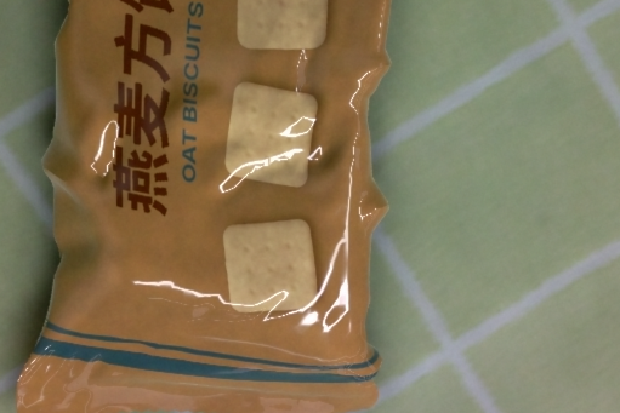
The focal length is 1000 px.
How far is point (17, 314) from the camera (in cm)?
18.2
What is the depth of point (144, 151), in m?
0.159
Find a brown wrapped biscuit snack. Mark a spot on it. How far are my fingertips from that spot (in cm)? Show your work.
Where the fingertips would meet: at (294, 290), depth ≈ 9.5 cm
Brown wrapped biscuit snack: at (256, 53), depth ≈ 15.9 cm
Forward = object depth − fingertip depth = 15.9 − 9.5 = 6.4 cm
Right of the fingertips ≈ 0.1 cm
Down from the fingertips ≈ -2.8 cm
Total distance = √(forward² + right² + down²) = √(6.4² + 0.1² + (-2.8)²) = 7.0 cm
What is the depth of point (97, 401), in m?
0.181
